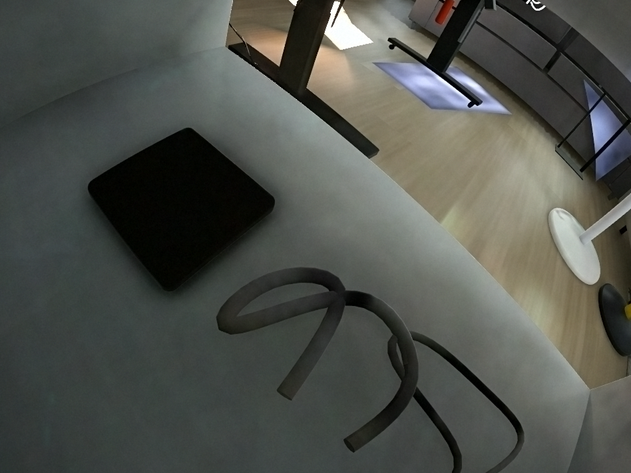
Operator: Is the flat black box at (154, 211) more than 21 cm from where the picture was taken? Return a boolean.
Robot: False
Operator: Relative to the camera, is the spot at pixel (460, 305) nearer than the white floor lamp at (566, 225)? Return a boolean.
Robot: True
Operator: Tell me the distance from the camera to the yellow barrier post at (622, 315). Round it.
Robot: Approximately 82 cm
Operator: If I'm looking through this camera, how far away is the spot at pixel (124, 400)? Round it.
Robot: Approximately 11 cm
